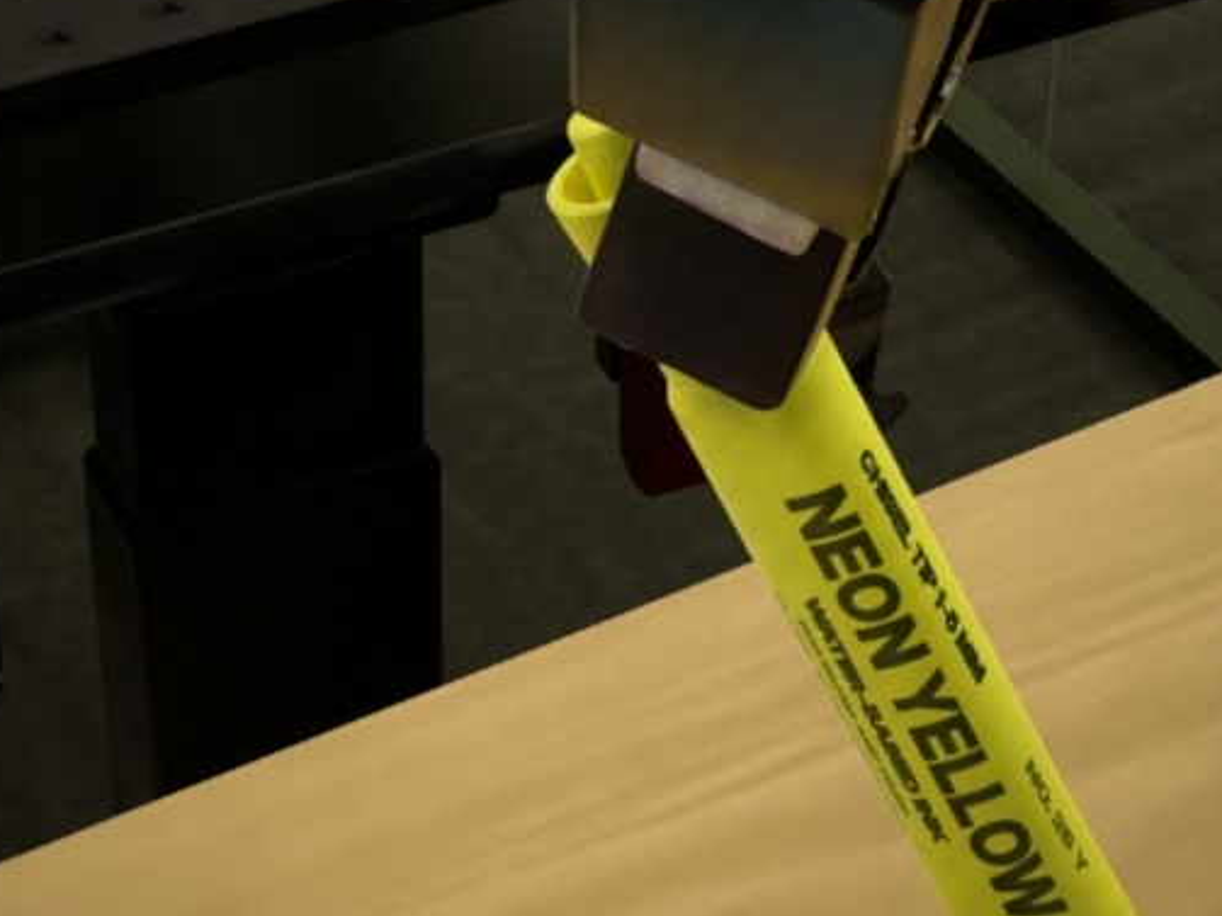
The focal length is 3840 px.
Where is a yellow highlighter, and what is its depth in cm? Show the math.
Pixel: (934, 781)
Opposite edges: (845, 728), (993, 649)
Apparent size = sqrt((993 - 845)^2 + (728 - 649)^2) = 168 px
Physical size: about 1.7 cm
Depth = focal length * physical size / apparent size = 3840 * 1.7 / 168 = 38.9 cm
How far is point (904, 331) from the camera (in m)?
1.98
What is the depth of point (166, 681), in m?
0.96
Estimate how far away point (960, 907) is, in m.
0.40
